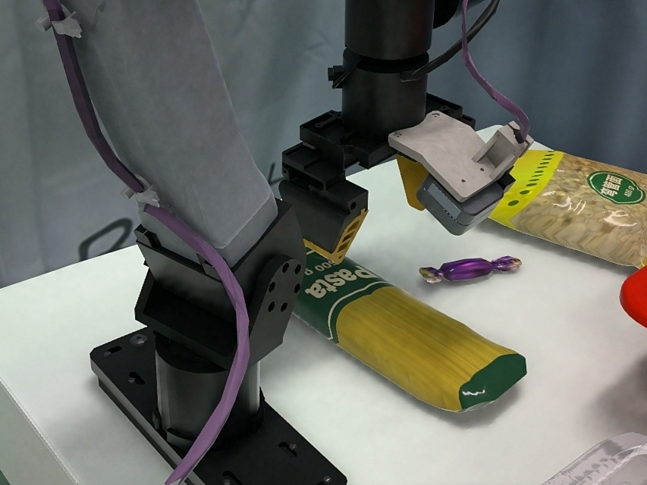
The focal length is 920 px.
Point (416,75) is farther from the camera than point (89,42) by 7 inches.
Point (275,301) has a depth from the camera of 20 inches.
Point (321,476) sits 21 inches from the camera.
